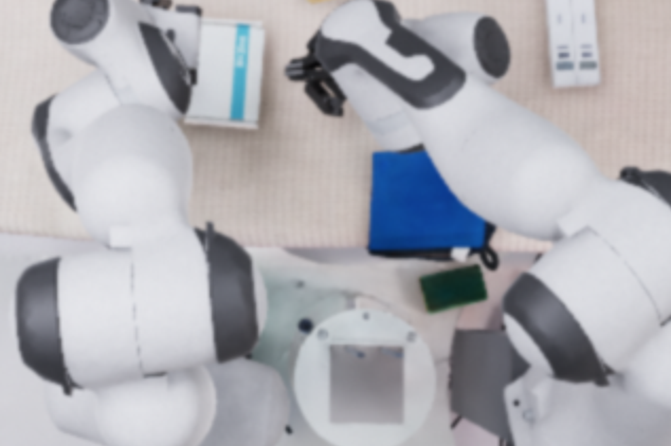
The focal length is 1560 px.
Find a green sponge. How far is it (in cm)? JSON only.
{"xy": [458, 282], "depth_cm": 258.4}
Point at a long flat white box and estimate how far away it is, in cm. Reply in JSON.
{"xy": [572, 66], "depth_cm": 201.7}
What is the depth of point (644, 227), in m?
1.34
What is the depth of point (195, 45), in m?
1.76
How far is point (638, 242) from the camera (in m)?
1.33
